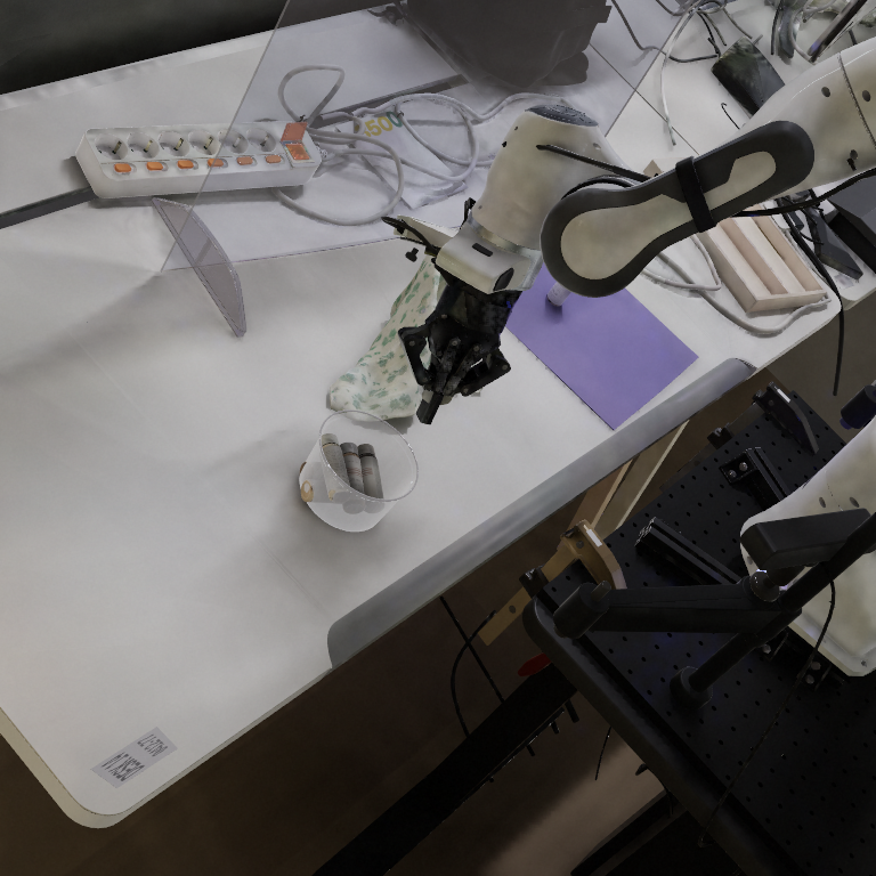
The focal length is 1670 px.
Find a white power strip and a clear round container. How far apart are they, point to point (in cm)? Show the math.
White power strip: at (146, 159), depth ≈ 189.7 cm
Clear round container: at (358, 431), depth ≈ 178.3 cm
Gap in the image plane ≈ 39.6 cm
Depth gap = 189.7 - 178.3 = 11.4 cm
Total distance = √(gap in the image plane² + depth gap²) = √(39.6² + 11.4²) = 41.2 cm
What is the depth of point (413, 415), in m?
1.92
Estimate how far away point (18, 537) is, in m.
1.54
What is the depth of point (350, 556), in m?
1.73
